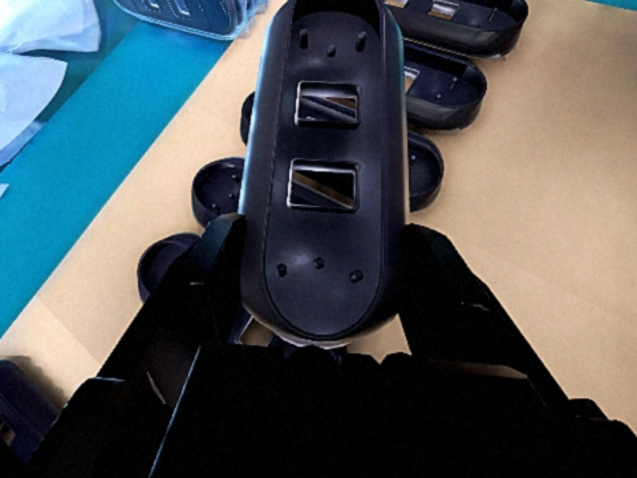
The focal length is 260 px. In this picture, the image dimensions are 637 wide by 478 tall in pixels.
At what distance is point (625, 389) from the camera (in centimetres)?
15.0

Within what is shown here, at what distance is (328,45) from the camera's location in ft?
0.404

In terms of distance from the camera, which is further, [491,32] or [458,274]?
[491,32]

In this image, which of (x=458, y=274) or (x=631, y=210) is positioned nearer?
(x=458, y=274)

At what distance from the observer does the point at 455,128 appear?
18.6cm

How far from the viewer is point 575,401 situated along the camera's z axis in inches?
1.81

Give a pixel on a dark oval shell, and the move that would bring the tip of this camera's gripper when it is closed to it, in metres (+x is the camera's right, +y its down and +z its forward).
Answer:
(451, 82), offset (0.090, -0.100, 0.086)

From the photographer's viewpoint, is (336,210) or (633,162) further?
(633,162)

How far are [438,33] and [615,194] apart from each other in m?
0.152

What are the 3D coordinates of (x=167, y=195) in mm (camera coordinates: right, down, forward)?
(-123, -35, 195)

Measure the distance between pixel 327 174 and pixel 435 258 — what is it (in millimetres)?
117

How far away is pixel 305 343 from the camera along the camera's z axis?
8.5 centimetres

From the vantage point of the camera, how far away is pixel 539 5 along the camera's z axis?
8.54 inches

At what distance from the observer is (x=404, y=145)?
4.03 inches

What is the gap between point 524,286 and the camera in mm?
165

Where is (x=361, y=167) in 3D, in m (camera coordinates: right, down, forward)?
(0.016, -0.029, 0.108)

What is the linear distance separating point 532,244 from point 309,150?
149 millimetres

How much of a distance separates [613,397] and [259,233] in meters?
0.196
